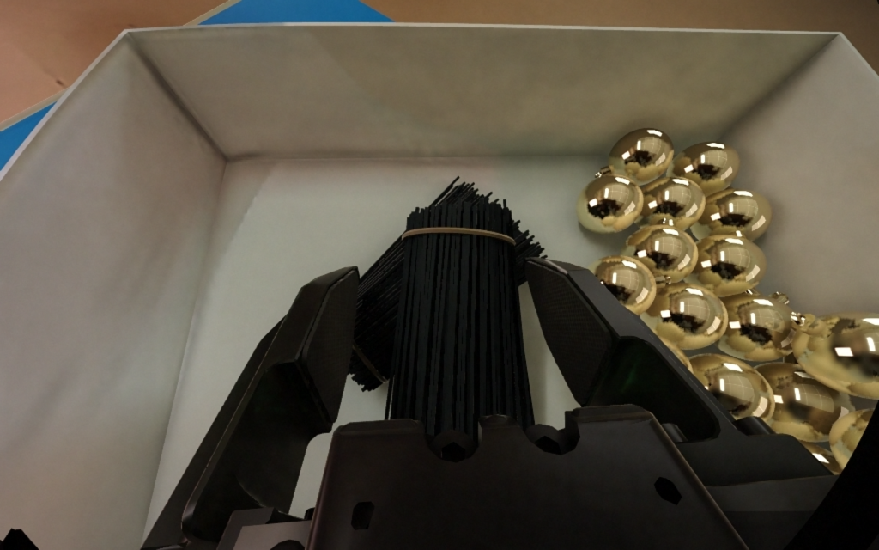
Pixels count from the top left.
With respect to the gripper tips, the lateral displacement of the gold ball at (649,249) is 99 mm to the right.
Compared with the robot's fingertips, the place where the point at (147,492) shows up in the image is lower.
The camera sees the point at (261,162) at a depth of 170 mm.
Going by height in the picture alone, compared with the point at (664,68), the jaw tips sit lower.
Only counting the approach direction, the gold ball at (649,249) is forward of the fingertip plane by 18 mm.
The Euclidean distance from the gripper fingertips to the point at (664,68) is 147 mm.
